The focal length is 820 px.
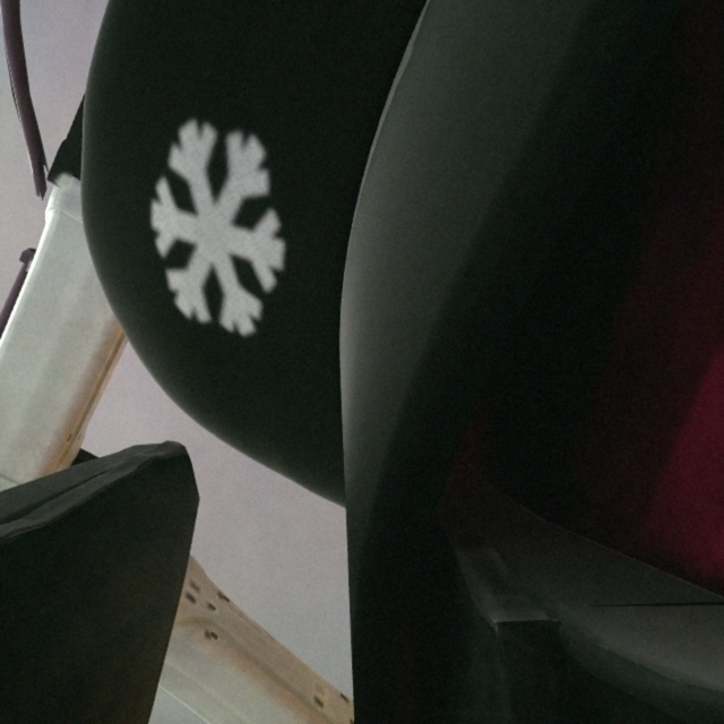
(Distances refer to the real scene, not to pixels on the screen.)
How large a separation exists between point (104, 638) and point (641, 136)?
69mm

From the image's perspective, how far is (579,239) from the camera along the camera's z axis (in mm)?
84

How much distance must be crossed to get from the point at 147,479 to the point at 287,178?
5.7 cm

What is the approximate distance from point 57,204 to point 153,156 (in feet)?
0.834

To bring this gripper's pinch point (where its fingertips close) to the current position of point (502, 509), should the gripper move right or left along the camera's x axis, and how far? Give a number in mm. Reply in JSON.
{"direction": "right", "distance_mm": 21}

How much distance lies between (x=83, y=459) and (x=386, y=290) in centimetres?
45.5

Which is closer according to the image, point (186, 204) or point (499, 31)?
point (499, 31)

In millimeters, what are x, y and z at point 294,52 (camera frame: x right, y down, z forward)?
(-10, -46, 123)

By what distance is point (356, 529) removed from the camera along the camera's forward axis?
73mm

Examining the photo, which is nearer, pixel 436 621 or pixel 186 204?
pixel 436 621

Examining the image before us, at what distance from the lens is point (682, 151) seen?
0.224ft

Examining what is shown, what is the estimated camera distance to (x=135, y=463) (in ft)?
0.286

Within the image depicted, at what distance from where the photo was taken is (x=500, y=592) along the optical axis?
0.051m

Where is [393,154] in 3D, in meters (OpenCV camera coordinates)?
(0.004, -0.025, 0.097)

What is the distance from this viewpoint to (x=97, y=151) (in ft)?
0.499

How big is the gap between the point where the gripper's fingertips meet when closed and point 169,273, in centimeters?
5.5

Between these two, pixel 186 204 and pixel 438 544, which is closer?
pixel 438 544

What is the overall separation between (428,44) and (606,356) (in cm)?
4.9

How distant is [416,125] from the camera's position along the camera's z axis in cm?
8.8

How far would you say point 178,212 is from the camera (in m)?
0.138

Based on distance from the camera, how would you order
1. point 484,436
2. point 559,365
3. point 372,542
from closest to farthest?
point 372,542, point 559,365, point 484,436

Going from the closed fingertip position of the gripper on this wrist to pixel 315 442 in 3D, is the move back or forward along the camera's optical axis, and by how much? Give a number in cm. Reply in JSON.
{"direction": "forward", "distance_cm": 4.8}

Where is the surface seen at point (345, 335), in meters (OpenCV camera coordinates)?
(-0.002, -0.004, 0.110)

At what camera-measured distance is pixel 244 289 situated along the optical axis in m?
0.138

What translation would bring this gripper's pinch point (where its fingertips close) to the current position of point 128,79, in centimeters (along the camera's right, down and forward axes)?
(-3.2, -6.0, 3.8)

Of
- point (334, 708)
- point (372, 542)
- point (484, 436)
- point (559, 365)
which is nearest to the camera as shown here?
point (372, 542)

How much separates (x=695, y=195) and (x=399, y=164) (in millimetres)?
35
